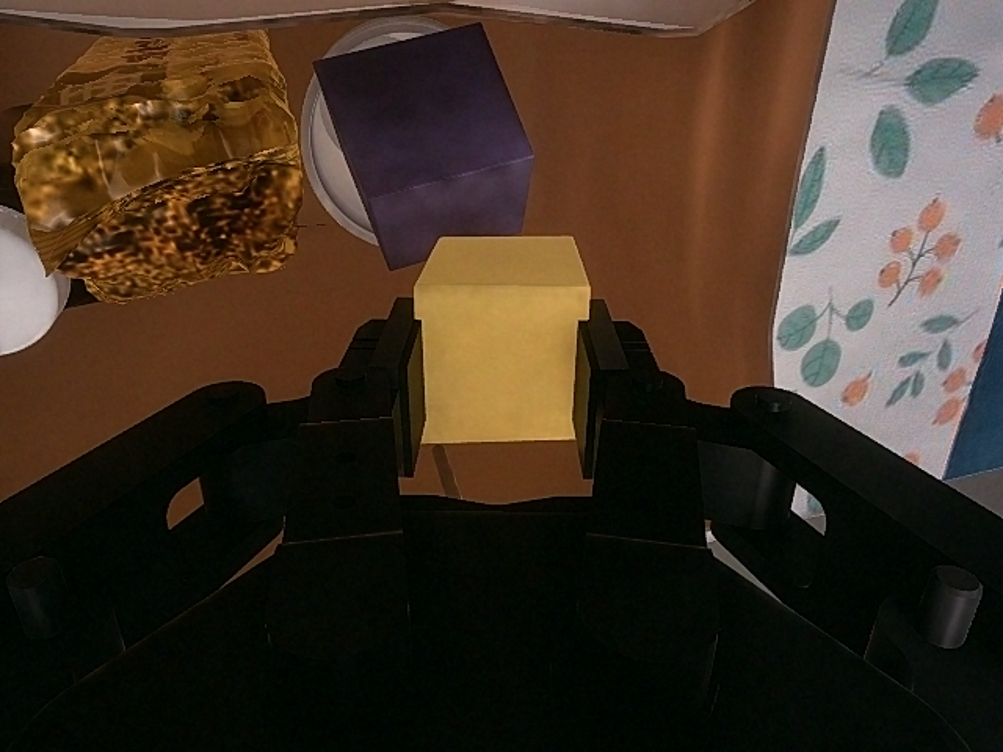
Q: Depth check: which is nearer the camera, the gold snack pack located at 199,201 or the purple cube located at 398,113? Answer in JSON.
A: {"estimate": "gold snack pack"}
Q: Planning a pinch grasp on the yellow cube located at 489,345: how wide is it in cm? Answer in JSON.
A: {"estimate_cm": 3.0}
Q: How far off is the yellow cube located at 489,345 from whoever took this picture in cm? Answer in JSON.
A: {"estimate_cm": 14.5}
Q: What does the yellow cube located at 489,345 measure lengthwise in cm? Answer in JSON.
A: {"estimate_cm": 4.6}
